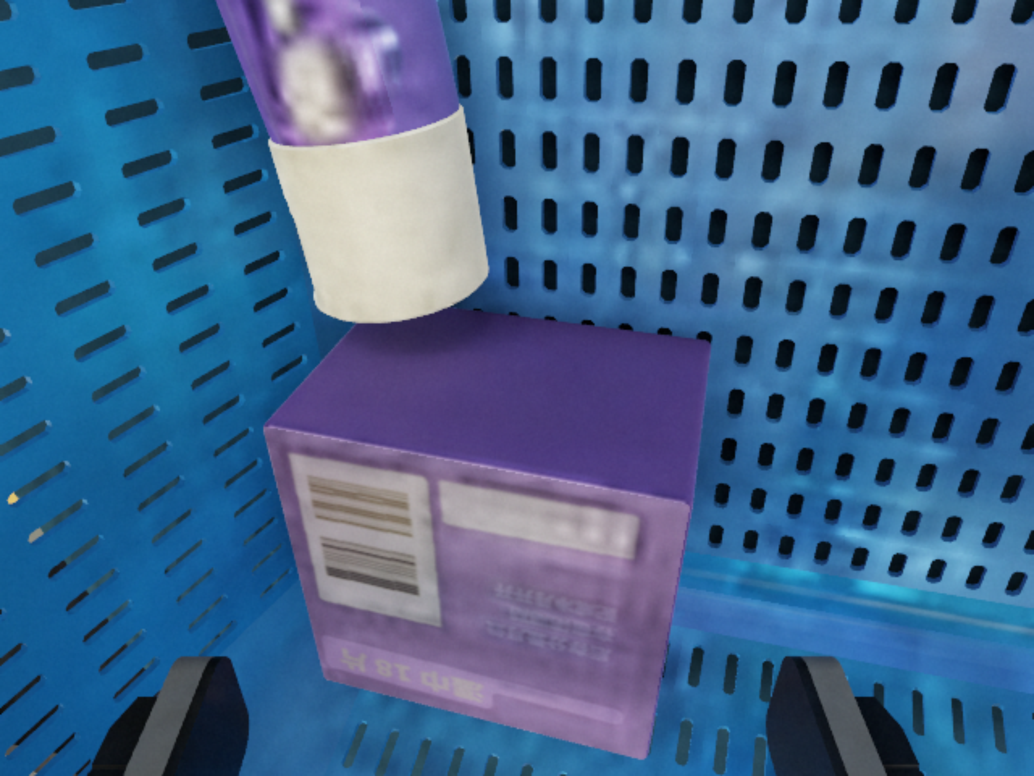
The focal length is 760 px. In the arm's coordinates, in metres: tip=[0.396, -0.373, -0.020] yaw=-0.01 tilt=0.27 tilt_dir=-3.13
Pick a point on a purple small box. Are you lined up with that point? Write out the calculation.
Purple small box: at (488, 587)
Where the gripper would land: (517, 628)
Error right in the picture ≈ -0.004 m
Error up in the picture ≈ 0.009 m
Picture right, in the arm's axes = (cos(yaw), sin(yaw)) = (cos(-0.01), sin(-0.01)) = (1.000, -0.010)
Picture up, in the arm's axes = (-sin(yaw), cos(yaw)) = (0.010, 1.000)
Move = error right × picture right + error up × picture up = -0.004 × (1.000, -0.010) + 0.009 × (0.010, 1.000) = (-0.004, 0.009) m
New position = tip + move = (0.396, -0.373) + (-0.004, 0.009) = (0.392, -0.364) m
Distance to move = √((-0.004)² + 0.009²) = 0.010 m
Lined up (within 0.02 m)? 0.010 < 0.02, so yes
